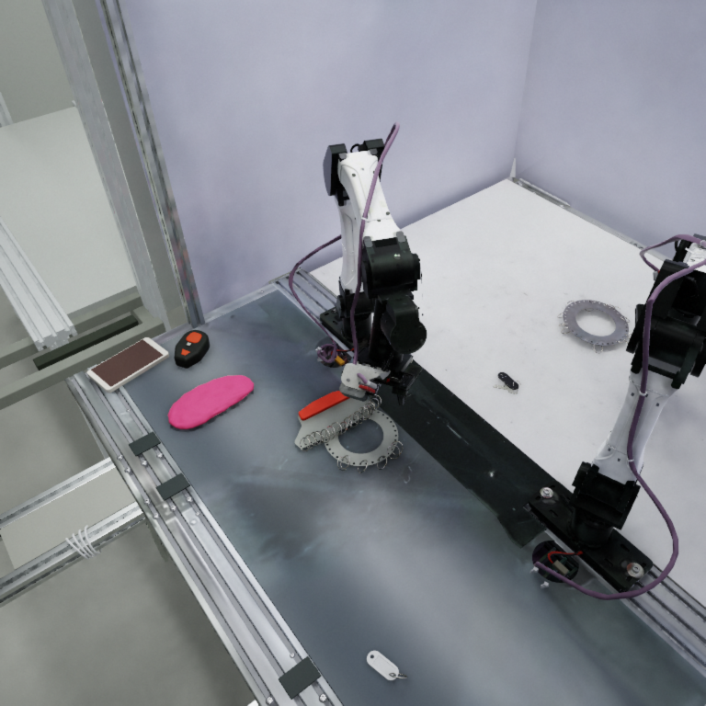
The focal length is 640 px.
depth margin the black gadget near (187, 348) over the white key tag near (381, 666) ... 0.4 m
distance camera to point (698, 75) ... 1.3 m
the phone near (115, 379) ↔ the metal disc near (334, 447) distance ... 0.5 m
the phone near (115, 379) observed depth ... 1.3 m
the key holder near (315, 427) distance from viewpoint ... 1.2 m
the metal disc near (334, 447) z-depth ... 1.2 m
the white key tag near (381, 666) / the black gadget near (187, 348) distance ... 0.7 m
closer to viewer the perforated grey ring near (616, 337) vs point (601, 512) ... point (601, 512)
